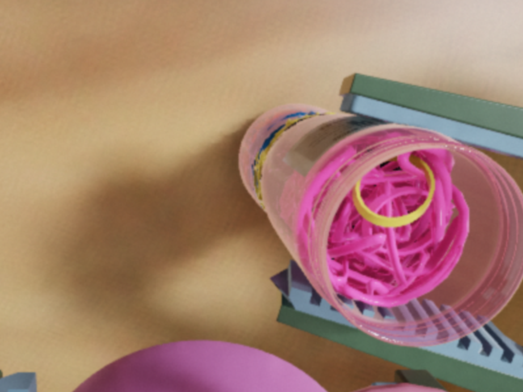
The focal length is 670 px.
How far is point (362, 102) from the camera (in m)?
0.12
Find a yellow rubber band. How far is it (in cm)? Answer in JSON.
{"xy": [418, 161], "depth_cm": 12.5}
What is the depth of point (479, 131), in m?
0.12
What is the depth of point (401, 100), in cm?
11.7
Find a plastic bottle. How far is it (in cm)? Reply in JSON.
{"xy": [503, 235], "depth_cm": 11.1}
